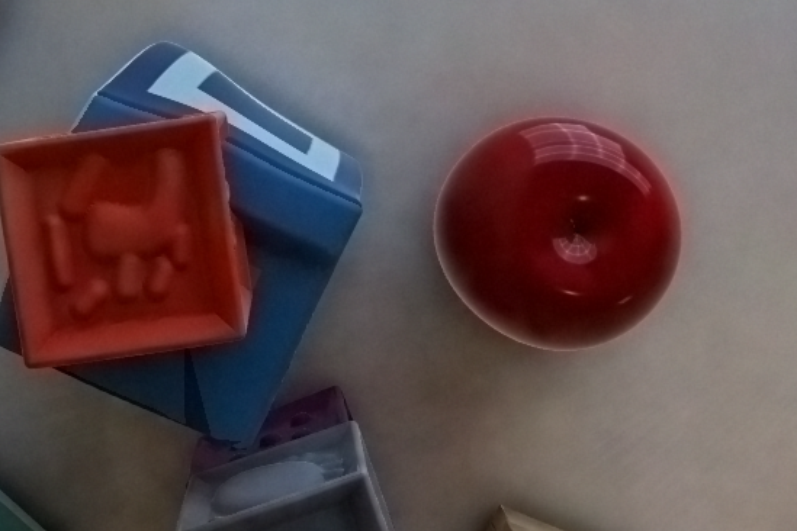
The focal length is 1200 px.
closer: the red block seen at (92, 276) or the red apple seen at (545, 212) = the red block
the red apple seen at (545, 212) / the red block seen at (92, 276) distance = 13.7cm
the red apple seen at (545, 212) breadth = 7.2cm
